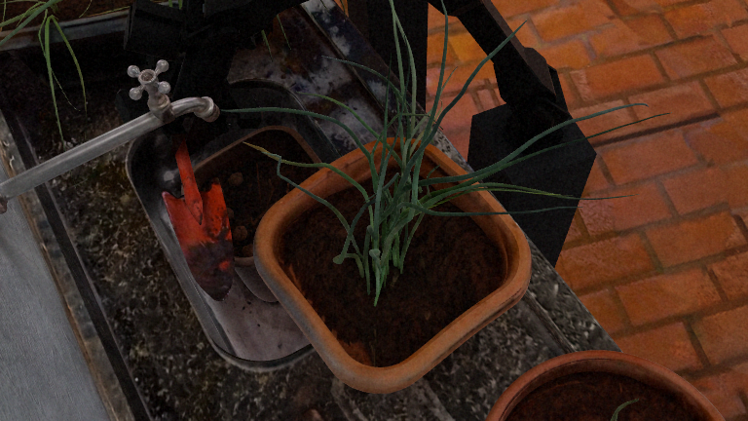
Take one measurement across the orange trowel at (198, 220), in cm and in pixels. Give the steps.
Actual size ≈ 7.3 cm
Edge pixels: (173, 229), (226, 211)
Apparent size = √((226 − 173)² + (229 − 211)²) = 56 px
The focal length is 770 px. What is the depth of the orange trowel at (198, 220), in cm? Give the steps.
Distance from the camera = focal length × actual size ÷ apparent size = 770 × 7.3 ÷ 56 = 100.4 cm
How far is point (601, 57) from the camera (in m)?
2.356
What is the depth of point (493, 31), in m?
0.946
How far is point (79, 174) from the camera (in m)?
1.175
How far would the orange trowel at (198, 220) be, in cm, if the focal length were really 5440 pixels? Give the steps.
Distance from the camera = focal length × actual size ÷ apparent size = 5440 × 7.3 ÷ 56 = 709.1 cm
